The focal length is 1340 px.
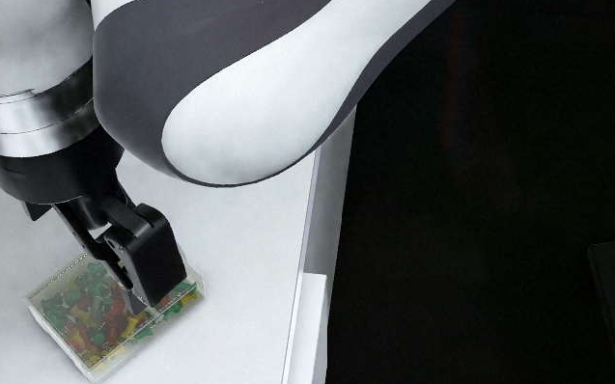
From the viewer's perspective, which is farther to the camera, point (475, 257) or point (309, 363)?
point (475, 257)

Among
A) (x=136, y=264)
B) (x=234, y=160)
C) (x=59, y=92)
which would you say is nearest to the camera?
(x=234, y=160)

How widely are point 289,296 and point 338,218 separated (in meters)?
0.81

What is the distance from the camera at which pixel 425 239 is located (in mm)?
1846

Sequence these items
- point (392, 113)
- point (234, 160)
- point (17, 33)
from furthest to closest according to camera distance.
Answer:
point (392, 113)
point (17, 33)
point (234, 160)

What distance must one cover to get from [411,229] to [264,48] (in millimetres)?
1395

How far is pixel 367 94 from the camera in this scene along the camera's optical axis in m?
1.97

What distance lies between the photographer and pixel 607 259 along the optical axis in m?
1.74

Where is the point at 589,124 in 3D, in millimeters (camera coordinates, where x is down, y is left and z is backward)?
(-96, -404, -1934)

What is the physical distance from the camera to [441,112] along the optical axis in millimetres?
1949

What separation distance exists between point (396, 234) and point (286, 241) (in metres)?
0.99

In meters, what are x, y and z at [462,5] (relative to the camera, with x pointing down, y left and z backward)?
(-0.283, -0.235, -2.041)

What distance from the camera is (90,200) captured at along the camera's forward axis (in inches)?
26.70

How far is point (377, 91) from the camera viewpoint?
1970mm

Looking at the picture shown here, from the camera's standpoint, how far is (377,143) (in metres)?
1.93

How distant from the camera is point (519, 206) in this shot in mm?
1869

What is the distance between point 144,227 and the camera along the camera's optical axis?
2.221ft

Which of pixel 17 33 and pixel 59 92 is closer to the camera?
pixel 17 33

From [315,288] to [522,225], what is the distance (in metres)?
0.98

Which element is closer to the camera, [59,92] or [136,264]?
[59,92]

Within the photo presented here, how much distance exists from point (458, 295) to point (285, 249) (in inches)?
37.92

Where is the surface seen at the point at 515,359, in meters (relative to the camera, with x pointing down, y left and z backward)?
(0.219, -0.271, -1.756)

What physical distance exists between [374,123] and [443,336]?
0.34 m
